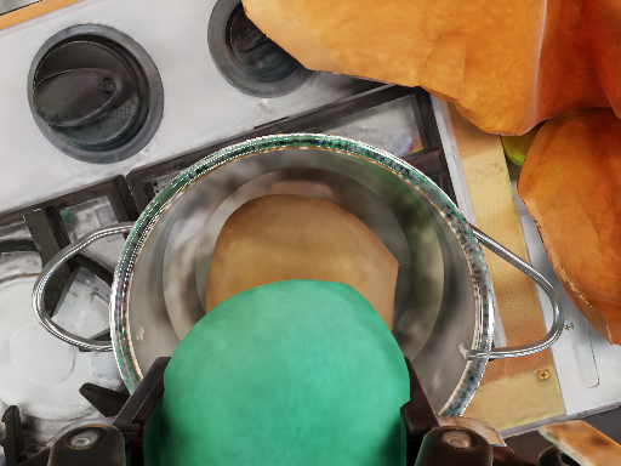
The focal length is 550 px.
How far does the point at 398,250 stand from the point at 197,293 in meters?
0.09

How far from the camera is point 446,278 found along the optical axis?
0.22 metres

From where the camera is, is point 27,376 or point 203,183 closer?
point 203,183

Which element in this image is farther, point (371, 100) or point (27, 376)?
point (27, 376)

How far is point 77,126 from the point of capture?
0.763 feet

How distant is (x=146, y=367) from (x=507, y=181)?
185mm

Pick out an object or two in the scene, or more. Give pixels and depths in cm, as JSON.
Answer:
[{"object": "stove knob", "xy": [95, 117], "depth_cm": 22.9}]

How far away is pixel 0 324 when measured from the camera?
262 millimetres

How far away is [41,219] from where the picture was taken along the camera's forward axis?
236 millimetres

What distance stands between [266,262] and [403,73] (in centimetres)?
9.5

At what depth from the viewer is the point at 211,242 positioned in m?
0.23

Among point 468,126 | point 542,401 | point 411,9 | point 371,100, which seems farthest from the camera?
point 542,401

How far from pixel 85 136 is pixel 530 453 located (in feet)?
0.85

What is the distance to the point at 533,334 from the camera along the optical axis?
28.5cm

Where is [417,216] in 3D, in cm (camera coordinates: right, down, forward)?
(4.5, -0.7, 22.9)

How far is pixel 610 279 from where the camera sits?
258 mm

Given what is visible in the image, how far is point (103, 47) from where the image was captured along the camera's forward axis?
0.742ft

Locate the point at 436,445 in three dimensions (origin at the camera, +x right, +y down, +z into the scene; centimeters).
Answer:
(2.1, 3.6, 9.3)
